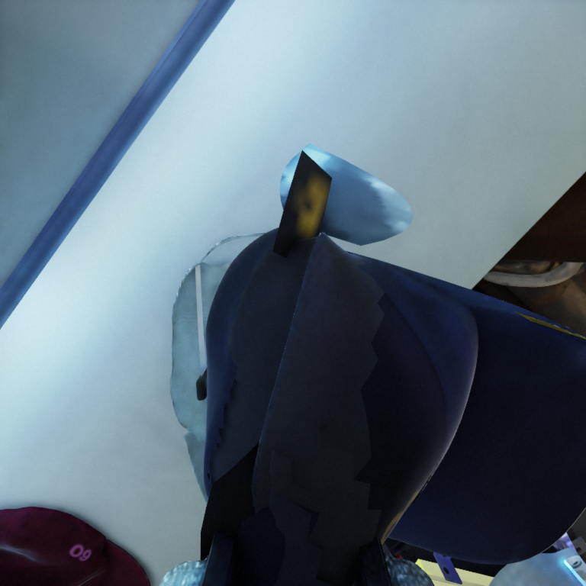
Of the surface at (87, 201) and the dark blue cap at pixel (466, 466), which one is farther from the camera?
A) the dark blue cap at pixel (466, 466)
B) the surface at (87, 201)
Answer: B
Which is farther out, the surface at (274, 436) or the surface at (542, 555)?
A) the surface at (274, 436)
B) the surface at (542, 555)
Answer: B
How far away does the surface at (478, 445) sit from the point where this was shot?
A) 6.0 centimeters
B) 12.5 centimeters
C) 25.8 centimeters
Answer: B
